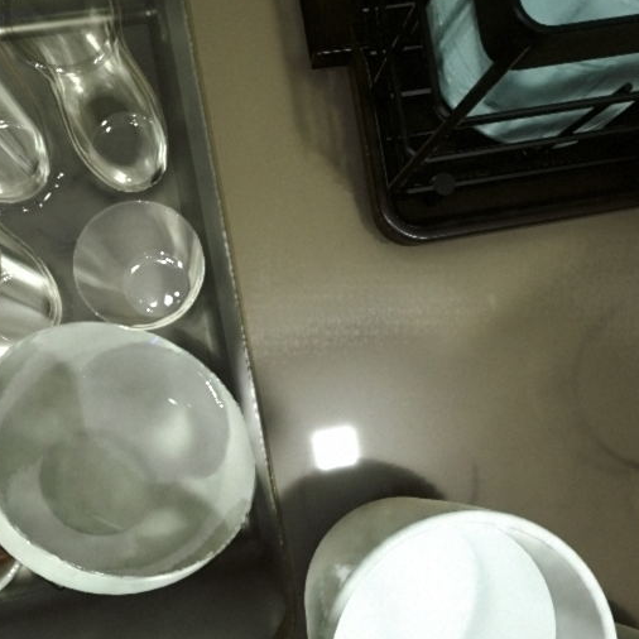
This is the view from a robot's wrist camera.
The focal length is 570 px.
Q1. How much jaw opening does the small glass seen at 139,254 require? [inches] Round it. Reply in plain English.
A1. The small glass seen at 139,254 measures 3in across.

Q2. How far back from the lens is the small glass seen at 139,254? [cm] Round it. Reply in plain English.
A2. The camera is separated from the small glass seen at 139,254 by 39cm.

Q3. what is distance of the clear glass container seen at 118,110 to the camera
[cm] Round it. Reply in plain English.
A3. The clear glass container seen at 118,110 is at a depth of 30cm.

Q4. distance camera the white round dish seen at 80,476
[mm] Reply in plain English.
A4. The white round dish seen at 80,476 appears at a camera distance of 358mm.

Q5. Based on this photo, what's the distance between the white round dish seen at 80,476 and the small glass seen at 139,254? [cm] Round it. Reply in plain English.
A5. distance from the white round dish seen at 80,476 to the small glass seen at 139,254 is roughly 15cm

